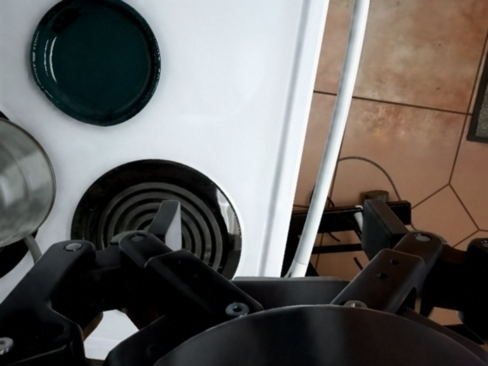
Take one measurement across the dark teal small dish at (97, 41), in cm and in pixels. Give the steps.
Real span ≈ 12.9 cm
Edges: (30, 63), (162, 63)
Span in the image = 162 - 30 = 132 px
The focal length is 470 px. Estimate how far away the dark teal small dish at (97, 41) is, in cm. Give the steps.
Depth = focal length × real span / span in the image = 470 × 12.9 / 132 = 45.9 cm
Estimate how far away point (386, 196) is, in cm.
137.9
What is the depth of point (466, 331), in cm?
69.2
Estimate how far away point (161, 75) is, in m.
0.490
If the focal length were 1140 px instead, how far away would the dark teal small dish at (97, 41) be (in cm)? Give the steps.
Depth = focal length × real span / span in the image = 1140 × 12.9 / 132 = 111.4 cm
